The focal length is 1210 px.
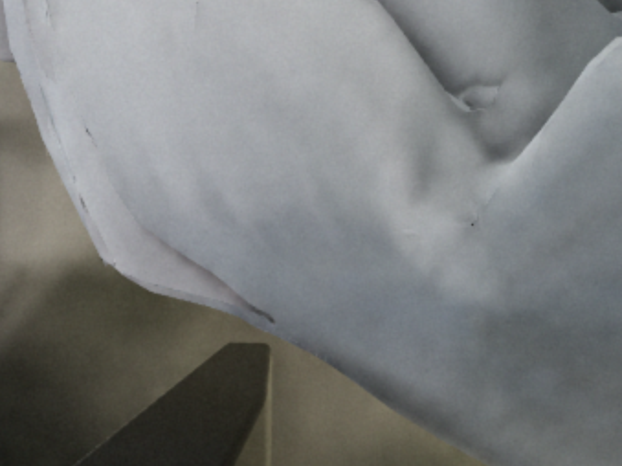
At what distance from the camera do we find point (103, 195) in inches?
2.41

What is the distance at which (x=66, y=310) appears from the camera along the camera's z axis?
0.504 feet

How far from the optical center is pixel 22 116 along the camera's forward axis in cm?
15.3

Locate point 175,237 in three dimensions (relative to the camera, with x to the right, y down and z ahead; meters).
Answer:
(-0.007, 0.000, 0.062)

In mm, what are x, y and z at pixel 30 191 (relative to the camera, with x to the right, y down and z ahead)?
(-36, -5, 153)

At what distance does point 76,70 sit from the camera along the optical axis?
0.06m

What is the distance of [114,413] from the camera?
154 mm

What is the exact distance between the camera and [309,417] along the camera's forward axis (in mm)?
154

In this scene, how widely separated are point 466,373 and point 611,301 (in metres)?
0.01

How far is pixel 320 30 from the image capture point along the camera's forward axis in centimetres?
5.2

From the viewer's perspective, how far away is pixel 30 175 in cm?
15.3

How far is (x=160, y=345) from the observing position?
154 mm

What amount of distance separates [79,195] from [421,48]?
19mm

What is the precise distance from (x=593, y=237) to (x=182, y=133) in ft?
0.07

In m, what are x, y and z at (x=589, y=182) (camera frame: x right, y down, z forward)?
(0.010, -0.002, 0.044)
